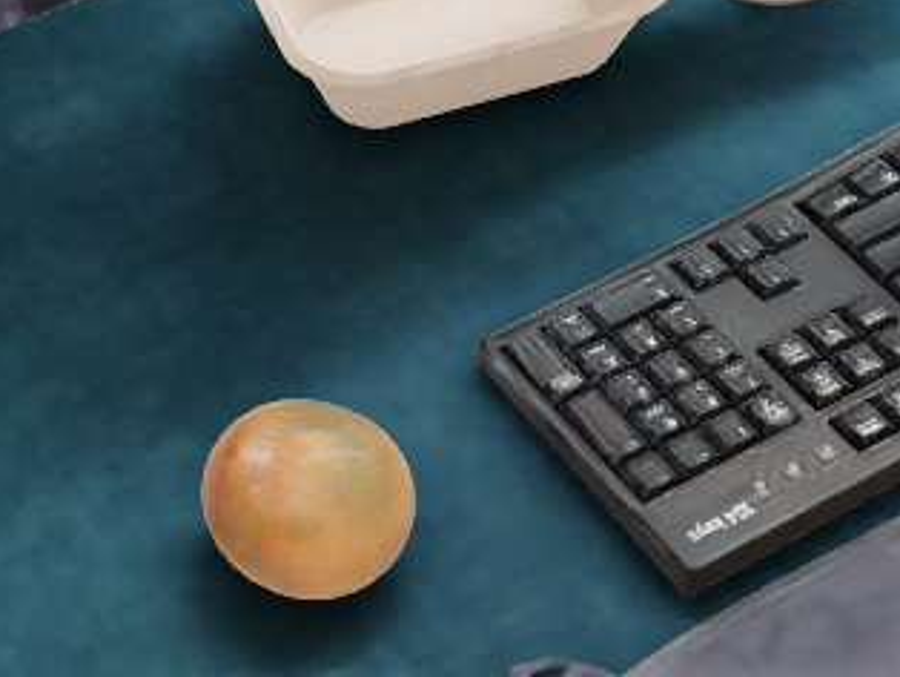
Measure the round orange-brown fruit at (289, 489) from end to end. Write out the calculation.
Real size ≈ 7.9 cm
Endpoints: (212, 451), (404, 547)
Size in pixels = sqrt((404 - 212)^2 + (547 - 451)^2) = 215 px
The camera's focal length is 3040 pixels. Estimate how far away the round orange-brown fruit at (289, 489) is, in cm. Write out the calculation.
Distance from the camera = focal length * real size / size in pixels = 3040 * 7.9 / 215 = 111.7 cm
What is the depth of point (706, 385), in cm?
118.5
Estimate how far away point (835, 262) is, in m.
1.242
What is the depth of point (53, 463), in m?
1.184
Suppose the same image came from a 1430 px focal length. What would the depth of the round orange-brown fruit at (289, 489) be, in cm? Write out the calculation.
Distance from the camera = focal length * real size / size in pixels = 1430 * 7.9 / 215 = 52.5 cm
